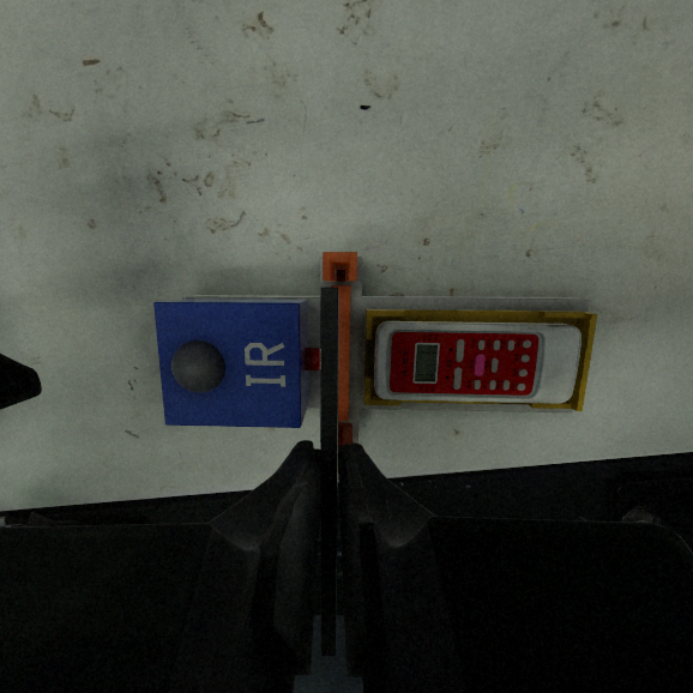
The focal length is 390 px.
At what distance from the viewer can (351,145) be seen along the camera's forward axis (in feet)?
0.968

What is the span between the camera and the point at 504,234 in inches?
12.02

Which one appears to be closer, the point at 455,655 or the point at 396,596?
the point at 455,655

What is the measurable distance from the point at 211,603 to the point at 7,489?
0.446m

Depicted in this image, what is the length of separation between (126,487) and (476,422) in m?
0.318

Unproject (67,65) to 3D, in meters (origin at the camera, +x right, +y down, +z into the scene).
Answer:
(-0.206, -0.199, 0.284)

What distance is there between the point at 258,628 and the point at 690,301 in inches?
15.20

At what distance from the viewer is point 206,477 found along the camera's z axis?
0.331m

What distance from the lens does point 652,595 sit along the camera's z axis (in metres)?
0.029

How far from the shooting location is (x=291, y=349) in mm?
236

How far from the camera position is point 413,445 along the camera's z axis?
32.8cm

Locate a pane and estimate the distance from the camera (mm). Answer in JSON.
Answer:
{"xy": [330, 368], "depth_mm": 112}

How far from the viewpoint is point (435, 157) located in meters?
0.297

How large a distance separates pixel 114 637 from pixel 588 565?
35mm

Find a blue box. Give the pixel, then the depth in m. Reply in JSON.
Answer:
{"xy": [259, 341], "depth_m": 0.235}

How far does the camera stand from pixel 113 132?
291mm

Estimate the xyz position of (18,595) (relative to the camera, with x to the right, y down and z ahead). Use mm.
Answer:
(-24, 19, 25)
